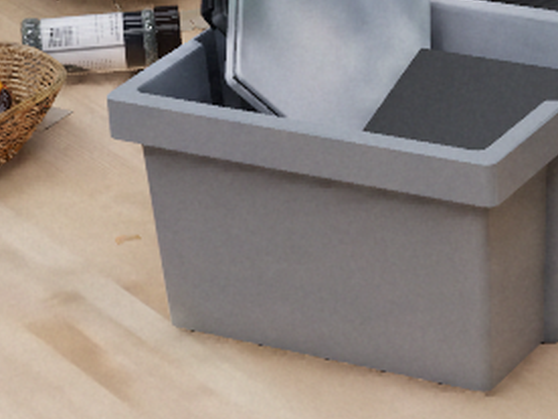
Q1. the depth at the oval brown basket @ (1, 148)?
A: 4.0 m
B: 2.2 m
A1. B

Q2. What distance separates the point at (494, 35) from the camera?
A: 1.0 m
B: 2.1 m
A2. B

Q3. Is the grey plastic storage bin @ (466, 306) nearer than 1 m to the camera or not?
A: Yes
B: No
A3. B

Q4. Please report the distance between the lens and the point at (514, 276).
A: 1.9 m
B: 1.2 m
A4. A

Q5. How far is the point at (328, 102) from me, looking through this camera?
A: 9.4 m
B: 4.3 m
C: 2.0 m
D: 20.6 m
A5. C

